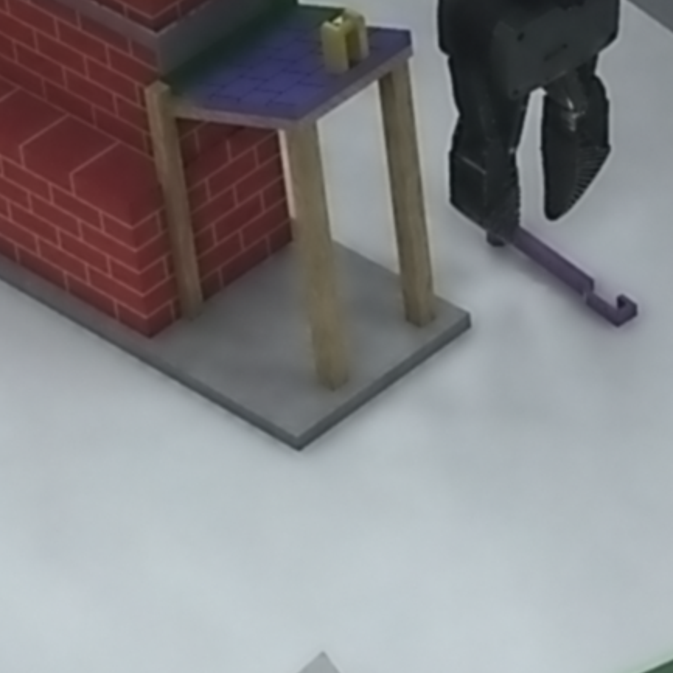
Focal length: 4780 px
- estimated 3D distance, the purple hooked bar located at (583,286) to the chimney breast located at (297,350): 0.16 metres.
- measured depth of the chimney breast located at (297,350): 2.52 metres.
- the purple hooked bar located at (583,286) z distance from camera: 2.54 metres.
- distance camera to pixel (482,275): 2.58 metres.
- camera-to-pixel (240,641) distance: 2.37 metres.
- distance between pixel (286,541) and pixel (482,275): 0.23 metres.
- Euclidean distance pixel (327,641) to pixel (366,547): 0.07 metres.
